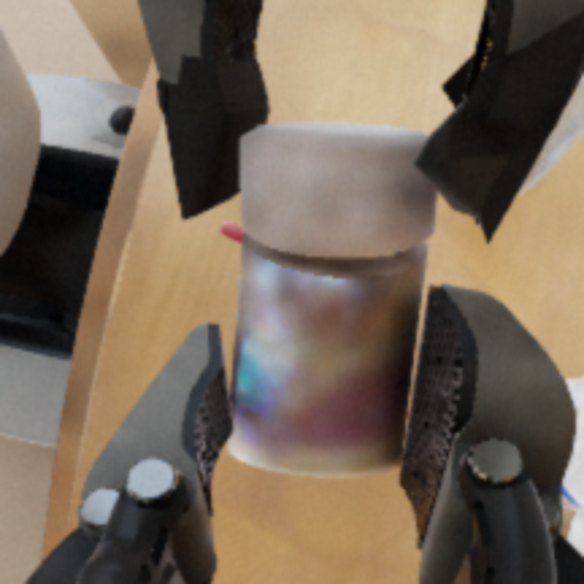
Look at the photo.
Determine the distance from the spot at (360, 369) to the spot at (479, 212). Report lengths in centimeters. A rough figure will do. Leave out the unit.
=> 4
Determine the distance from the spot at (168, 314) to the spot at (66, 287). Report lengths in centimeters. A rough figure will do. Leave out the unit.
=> 57
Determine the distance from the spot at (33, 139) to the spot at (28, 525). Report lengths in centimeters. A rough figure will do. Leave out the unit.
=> 101
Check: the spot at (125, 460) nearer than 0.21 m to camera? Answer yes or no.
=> Yes.
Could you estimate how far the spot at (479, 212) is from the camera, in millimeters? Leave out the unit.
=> 81
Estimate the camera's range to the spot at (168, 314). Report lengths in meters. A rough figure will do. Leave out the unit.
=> 0.40
